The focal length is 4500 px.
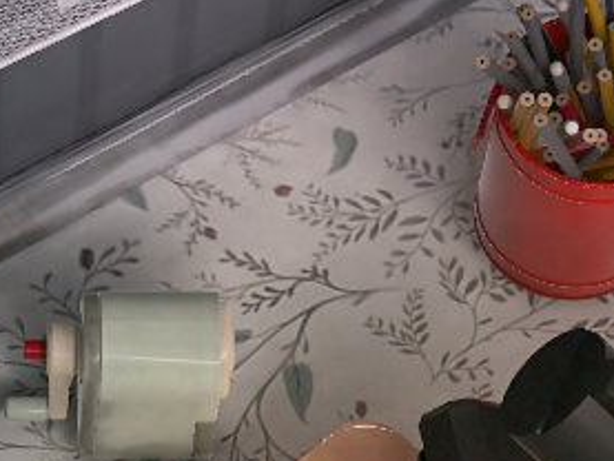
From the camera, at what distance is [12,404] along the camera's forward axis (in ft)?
6.953

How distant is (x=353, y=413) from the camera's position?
2.160 meters

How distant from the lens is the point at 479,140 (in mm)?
2147

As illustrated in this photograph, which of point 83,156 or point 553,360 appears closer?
point 553,360

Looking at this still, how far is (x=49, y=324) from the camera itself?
6.863 ft

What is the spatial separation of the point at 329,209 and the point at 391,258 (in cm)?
4.0

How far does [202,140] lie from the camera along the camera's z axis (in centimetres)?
223.6

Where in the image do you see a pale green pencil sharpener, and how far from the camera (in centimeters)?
(156, 395), 208.2 centimeters

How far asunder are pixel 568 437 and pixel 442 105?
40.8 centimetres

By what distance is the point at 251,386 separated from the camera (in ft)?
7.097

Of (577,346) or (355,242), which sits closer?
(577,346)

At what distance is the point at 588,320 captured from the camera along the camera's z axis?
2196 millimetres

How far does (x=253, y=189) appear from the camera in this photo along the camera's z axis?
221.7cm

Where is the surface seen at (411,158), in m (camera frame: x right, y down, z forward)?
(0.052, -0.036, 2.233)

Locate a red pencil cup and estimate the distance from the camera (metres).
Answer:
(517, 222), 2.158 metres

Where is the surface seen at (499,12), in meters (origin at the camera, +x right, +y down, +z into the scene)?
(0.098, -0.111, 2.279)

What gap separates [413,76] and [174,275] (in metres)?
0.168

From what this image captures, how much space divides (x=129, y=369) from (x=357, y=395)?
0.142m
